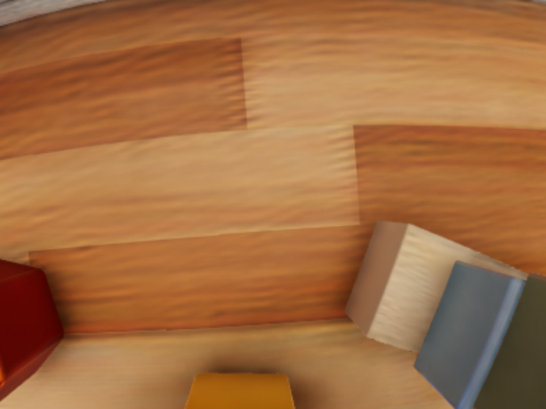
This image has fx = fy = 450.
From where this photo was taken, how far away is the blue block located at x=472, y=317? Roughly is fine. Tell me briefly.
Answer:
About 3 in.
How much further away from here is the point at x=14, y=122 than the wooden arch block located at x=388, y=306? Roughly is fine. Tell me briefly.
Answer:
About 1 in.
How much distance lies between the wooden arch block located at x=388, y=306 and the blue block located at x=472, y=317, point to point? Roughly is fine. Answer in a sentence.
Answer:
It's about 1 in.
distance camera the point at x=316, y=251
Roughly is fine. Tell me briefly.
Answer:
5 in from the camera.
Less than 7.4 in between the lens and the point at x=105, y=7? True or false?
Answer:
True.
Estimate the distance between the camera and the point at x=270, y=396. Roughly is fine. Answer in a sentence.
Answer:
I'd estimate 4 in.
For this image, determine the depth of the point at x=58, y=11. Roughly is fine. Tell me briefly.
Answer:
Roughly 5 in.
